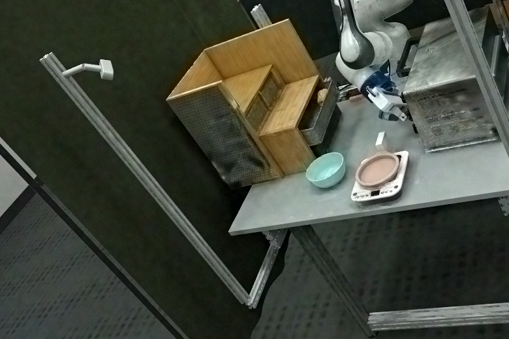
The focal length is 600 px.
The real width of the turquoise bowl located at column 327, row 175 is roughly 0.12 m.
